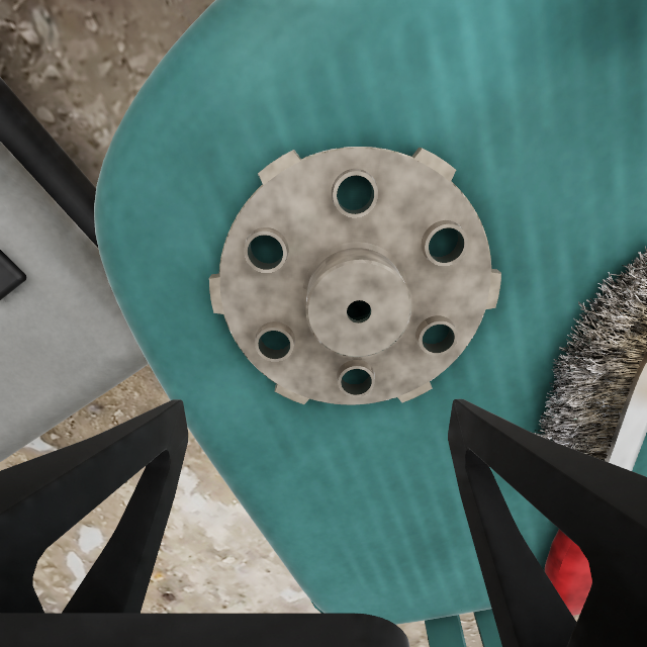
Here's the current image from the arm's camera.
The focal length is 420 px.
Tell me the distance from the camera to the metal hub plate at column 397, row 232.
17.8 cm.
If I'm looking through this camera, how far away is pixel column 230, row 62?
15.7 cm.
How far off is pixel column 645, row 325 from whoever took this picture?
19.1 cm.
